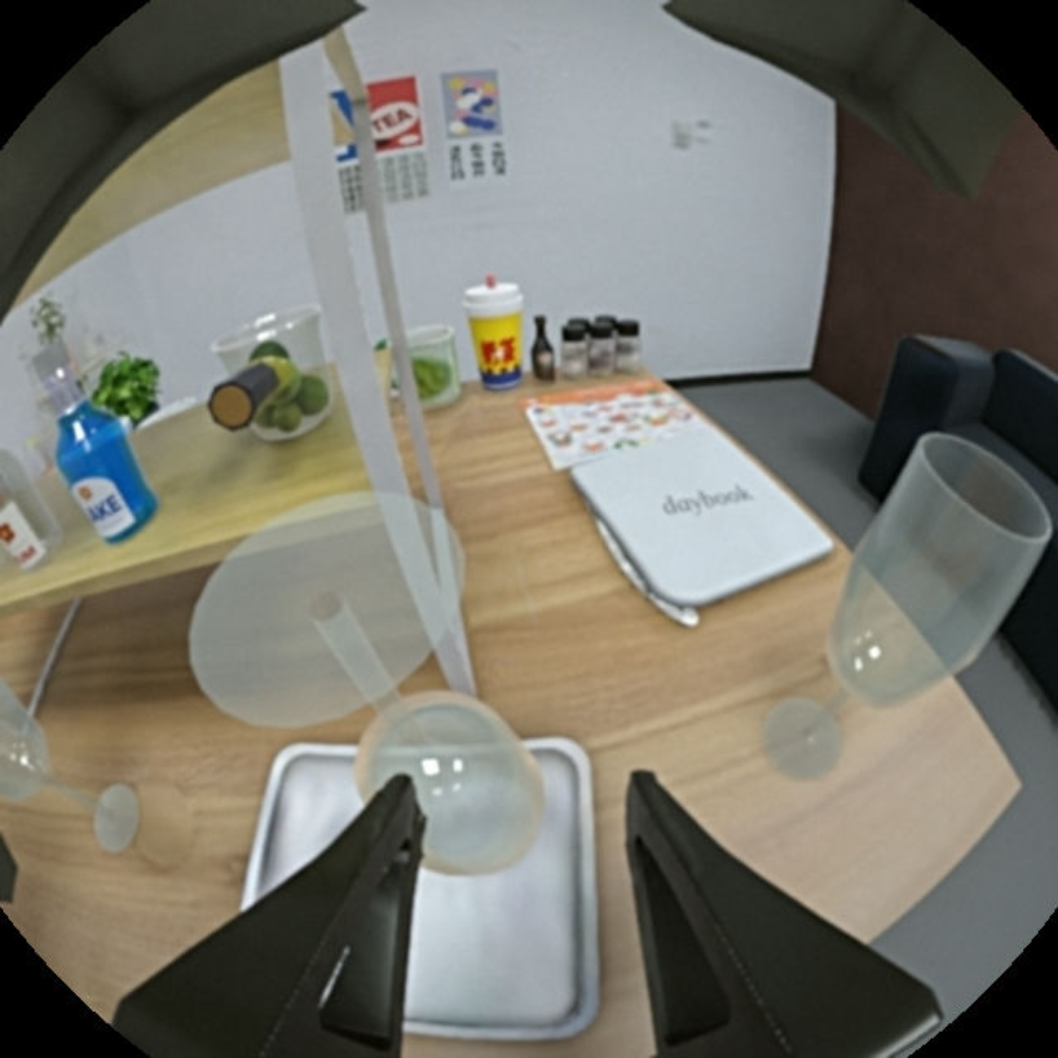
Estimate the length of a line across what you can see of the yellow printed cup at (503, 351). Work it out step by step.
Physical size: about 6.8 cm
Edges: (474, 355), (522, 349)
Size in the image = sqrt((522 - 474)^2 + (355 - 349)^2) = 48 px
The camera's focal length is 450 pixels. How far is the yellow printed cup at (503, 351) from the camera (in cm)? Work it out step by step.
Distance from the camera = focal length * physical size / size in the image = 450 * 6.8 / 48 = 63.8 cm
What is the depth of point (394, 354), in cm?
32.1
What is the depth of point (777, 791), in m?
0.207
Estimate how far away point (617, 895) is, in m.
0.177
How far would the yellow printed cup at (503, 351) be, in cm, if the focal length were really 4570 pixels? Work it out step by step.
Distance from the camera = focal length * physical size / size in the image = 4570 * 6.8 / 48 = 647.4 cm
